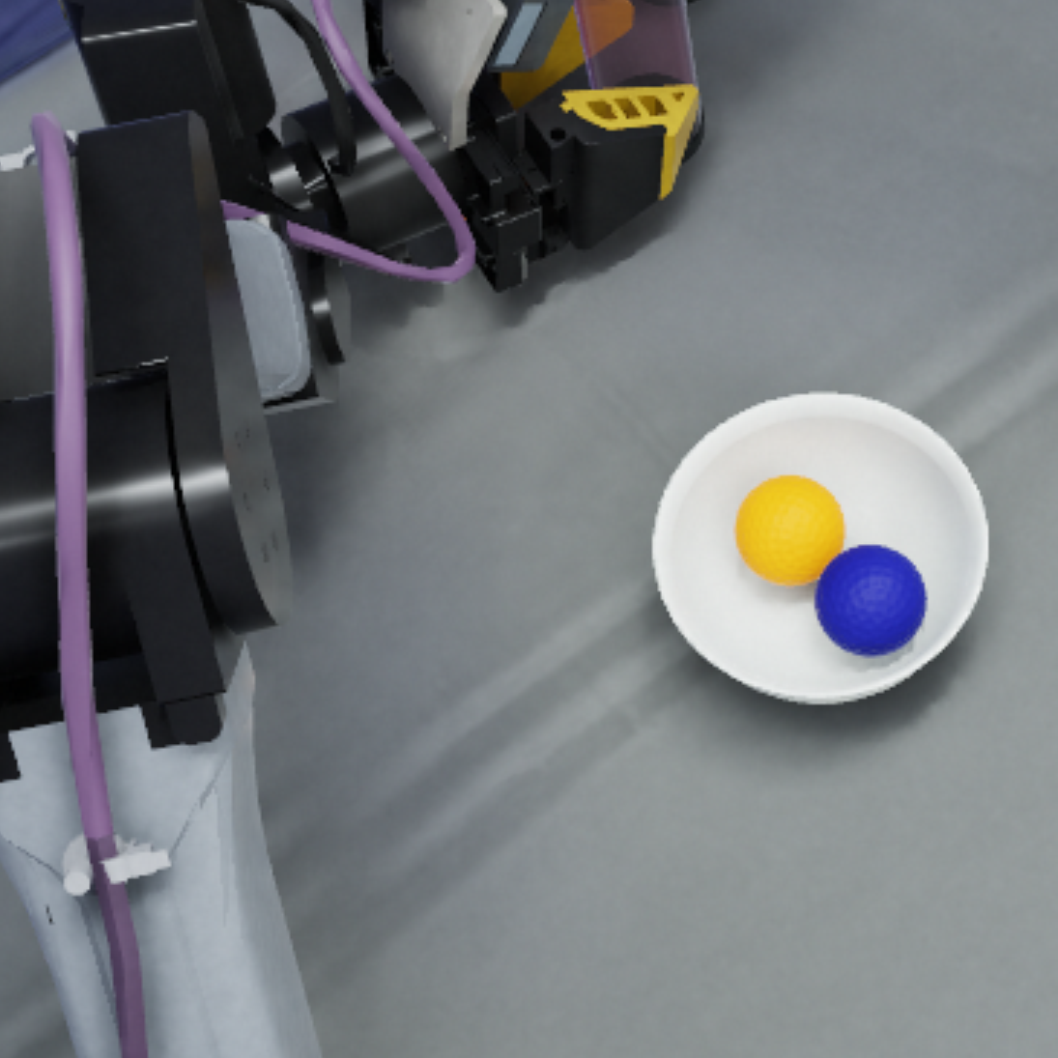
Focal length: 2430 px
Query: How broad is the blue golf ball at (882,610)?
Result: around 3.8 cm
Query: Tell me the distance from the viewpoint to the blue golf ball at (882,610).
Result: around 81.6 cm
